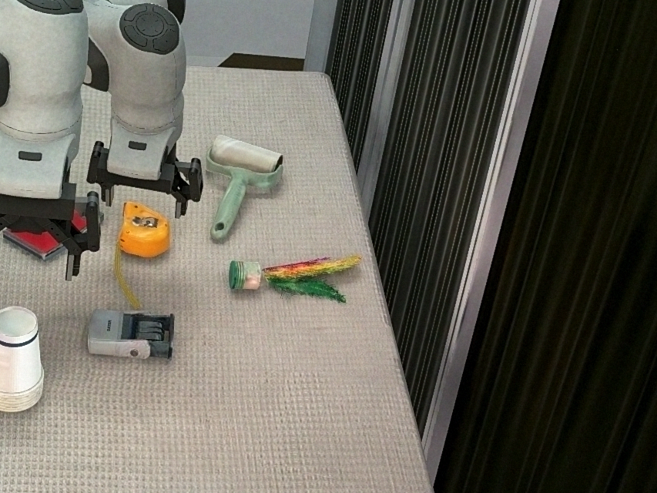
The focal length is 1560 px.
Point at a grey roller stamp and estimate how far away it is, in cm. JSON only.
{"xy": [129, 335], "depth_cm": 192.1}
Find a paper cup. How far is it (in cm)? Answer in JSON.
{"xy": [19, 361], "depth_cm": 178.7}
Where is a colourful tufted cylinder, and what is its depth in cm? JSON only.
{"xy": [241, 269], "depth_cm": 202.7}
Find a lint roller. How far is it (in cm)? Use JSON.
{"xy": [235, 154], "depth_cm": 222.2}
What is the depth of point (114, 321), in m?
1.93
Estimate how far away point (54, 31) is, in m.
1.38
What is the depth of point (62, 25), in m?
1.38
